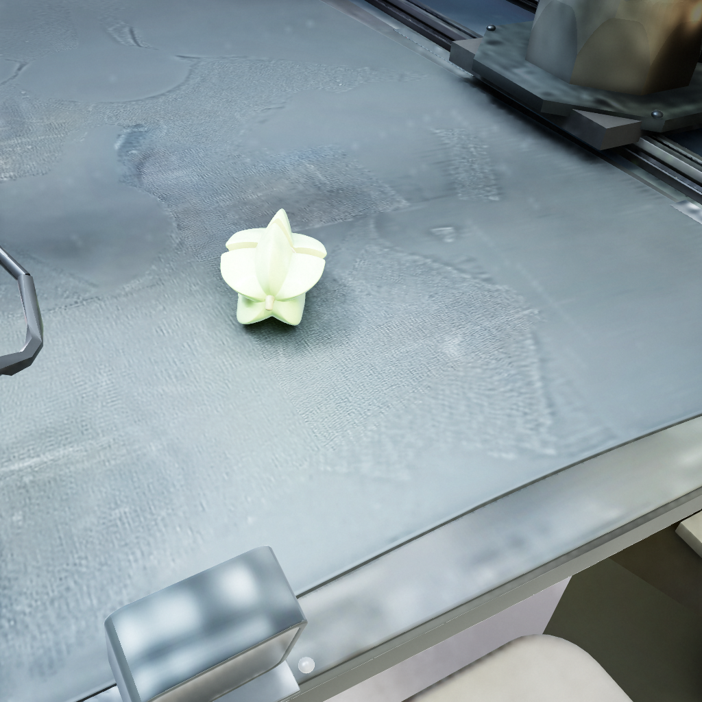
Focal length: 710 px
Query: Checking: how far is pixel [550, 458] from my camera right now?
Result: About 11.7 inches
Query: What distance is there between the green toy star fruit at [261, 290] and pixel [341, 679]?
Result: About 6.6 inches
Query: Depth estimate for the green toy star fruit at [261, 290], please.
Result: About 12.7 inches
Query: How far into the scene is pixel [308, 127], counting from the camera?
Result: About 20.7 inches
Query: Which object has the greater depth, pixel [593, 517] or pixel [341, 679]?
Result: Pixel [593, 517]
Query: From this vantage point, how far off is pixel [253, 508]?
Result: About 10.6 inches
Query: What's the camera depth reading for pixel [605, 423]?
Result: About 12.4 inches
Query: In this picture, how far from the camera is pixel [406, 324]?
Result: About 14.1 inches
